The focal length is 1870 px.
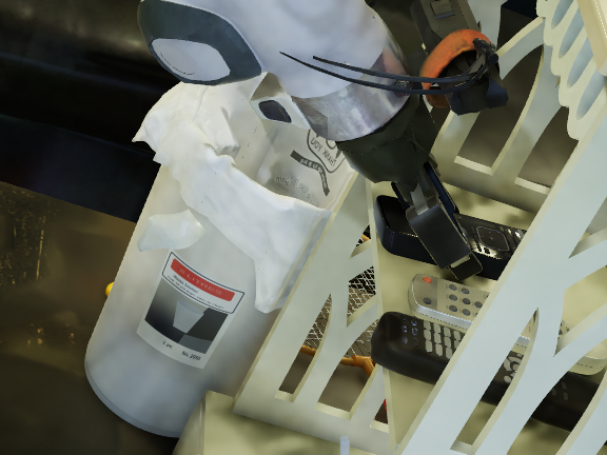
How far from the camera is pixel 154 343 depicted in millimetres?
1744

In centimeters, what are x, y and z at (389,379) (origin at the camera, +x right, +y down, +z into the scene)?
(6.2, 10.9, 134.1)

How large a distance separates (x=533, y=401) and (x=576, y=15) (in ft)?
0.849

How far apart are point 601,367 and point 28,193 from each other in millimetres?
820

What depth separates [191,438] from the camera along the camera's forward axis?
1.749 metres

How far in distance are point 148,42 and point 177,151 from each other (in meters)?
0.288

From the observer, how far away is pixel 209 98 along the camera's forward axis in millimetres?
1722

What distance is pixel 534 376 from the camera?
1238 mm

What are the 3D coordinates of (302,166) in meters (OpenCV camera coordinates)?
(-0.001, -0.059, 1.826)

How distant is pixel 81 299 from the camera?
193.9 cm

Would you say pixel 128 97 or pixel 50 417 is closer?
pixel 50 417

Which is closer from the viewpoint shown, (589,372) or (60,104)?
(589,372)

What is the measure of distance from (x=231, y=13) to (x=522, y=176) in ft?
4.157

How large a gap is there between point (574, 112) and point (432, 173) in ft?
0.886

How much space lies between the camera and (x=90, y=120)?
240.7 cm

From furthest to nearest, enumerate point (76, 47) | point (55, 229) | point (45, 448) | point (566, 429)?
point (76, 47)
point (55, 229)
point (45, 448)
point (566, 429)

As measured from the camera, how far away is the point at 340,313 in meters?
1.687

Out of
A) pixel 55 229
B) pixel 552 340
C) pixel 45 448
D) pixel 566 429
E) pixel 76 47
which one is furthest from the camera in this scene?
pixel 76 47

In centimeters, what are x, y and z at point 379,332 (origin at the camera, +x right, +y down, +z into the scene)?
(5.5, 7.6, 134.6)

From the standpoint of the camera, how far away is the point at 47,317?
189.4 cm

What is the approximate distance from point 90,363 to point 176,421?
0.349ft

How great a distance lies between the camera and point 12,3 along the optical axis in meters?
2.392

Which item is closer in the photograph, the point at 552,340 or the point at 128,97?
the point at 552,340
